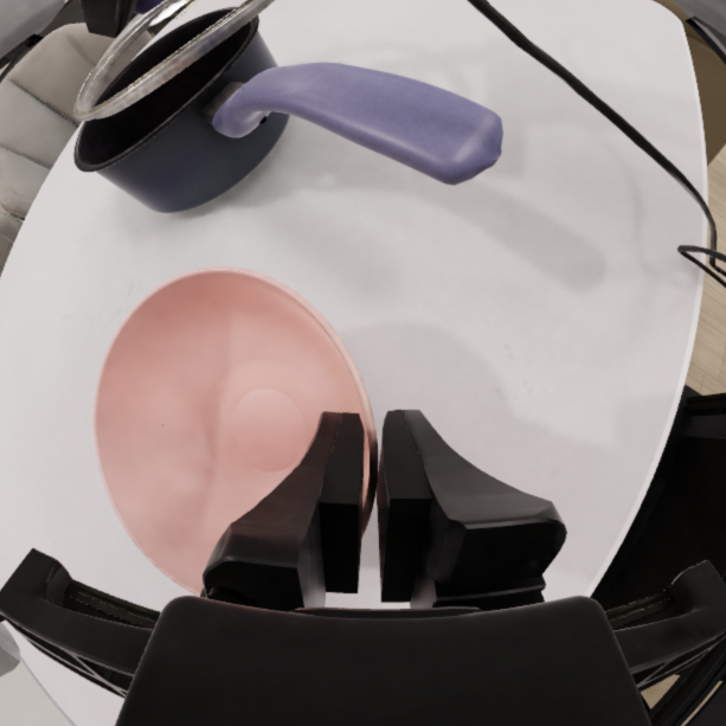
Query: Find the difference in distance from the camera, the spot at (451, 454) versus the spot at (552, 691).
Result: about 2.8 in
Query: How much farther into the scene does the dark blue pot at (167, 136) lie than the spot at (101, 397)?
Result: about 0.9 in
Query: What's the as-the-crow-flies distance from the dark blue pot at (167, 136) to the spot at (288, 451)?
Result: about 7.4 in
